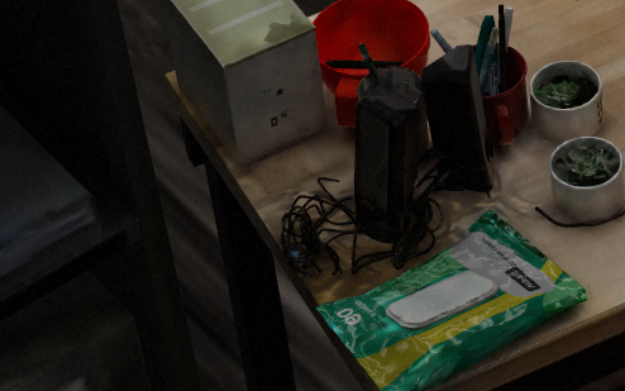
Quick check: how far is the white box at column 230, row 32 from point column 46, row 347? 0.66 m
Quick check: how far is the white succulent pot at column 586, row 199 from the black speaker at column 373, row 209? 0.23 m
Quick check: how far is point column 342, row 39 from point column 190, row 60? 0.19 m
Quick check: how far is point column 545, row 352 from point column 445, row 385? 0.12 m
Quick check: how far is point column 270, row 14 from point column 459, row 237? 0.33 m
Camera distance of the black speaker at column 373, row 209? 3.49 m
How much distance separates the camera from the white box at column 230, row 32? 3.55 m
